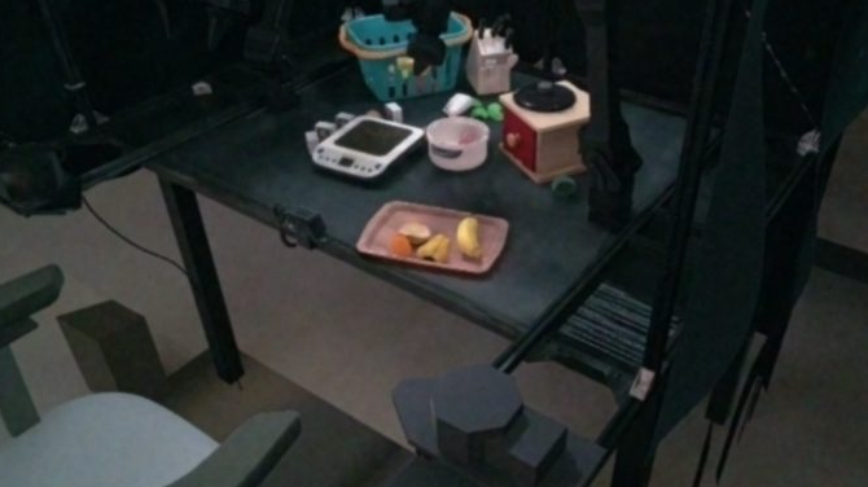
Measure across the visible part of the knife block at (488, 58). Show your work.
Real size ≈ 12.0 cm
Opposite edges: (485, 94), (491, 37)
Size in pixels = √((491 − 485)² + (94 − 37)²) = 57 px
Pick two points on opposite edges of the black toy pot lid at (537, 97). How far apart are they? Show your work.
Real size ≈ 11.3 cm
Opposite edges: (513, 97), (576, 97)
Size in pixels = 576 − 513 = 63 px
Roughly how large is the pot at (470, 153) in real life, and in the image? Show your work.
Real size ≈ 10.7 cm
Opposite edges: (428, 143), (487, 143)
Size in pixels = 487 − 428 = 59 px
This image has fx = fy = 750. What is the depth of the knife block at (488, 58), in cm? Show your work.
Distance = focal length × real size ÷ size in pixels = 750 × 12.0 ÷ 57 = 157.9 cm
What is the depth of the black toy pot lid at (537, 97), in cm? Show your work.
Distance = focal length × real size ÷ size in pixels = 750 × 11.3 ÷ 63 = 134.5 cm
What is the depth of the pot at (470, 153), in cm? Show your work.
Distance = focal length × real size ÷ size in pixels = 750 × 10.7 ÷ 59 = 136.0 cm
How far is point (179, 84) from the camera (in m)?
1.67
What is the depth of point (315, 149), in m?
1.38
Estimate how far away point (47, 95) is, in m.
1.42
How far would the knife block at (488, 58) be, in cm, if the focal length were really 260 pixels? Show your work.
Distance = focal length × real size ÷ size in pixels = 260 × 12.0 ÷ 57 = 54.7 cm
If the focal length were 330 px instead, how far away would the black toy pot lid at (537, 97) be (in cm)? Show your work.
Distance = focal length × real size ÷ size in pixels = 330 × 11.3 ÷ 63 = 59.2 cm
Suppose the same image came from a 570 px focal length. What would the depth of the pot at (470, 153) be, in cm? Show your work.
Distance = focal length × real size ÷ size in pixels = 570 × 10.7 ÷ 59 = 103.4 cm
